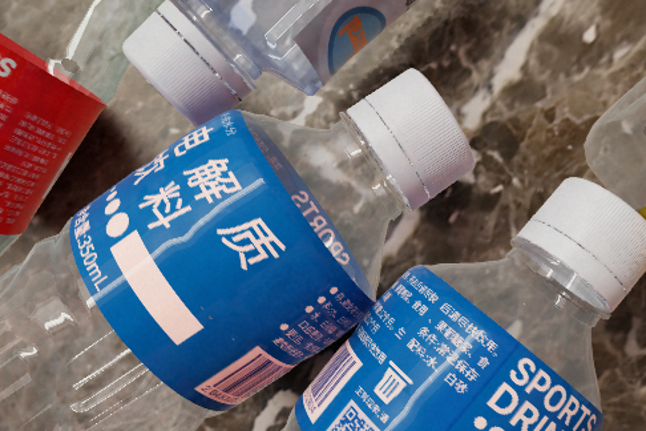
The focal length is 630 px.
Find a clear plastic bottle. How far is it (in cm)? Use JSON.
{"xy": [27, 361], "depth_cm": 13.7}
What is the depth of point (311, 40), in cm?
15.6
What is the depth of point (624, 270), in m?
0.149
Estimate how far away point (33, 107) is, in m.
0.157
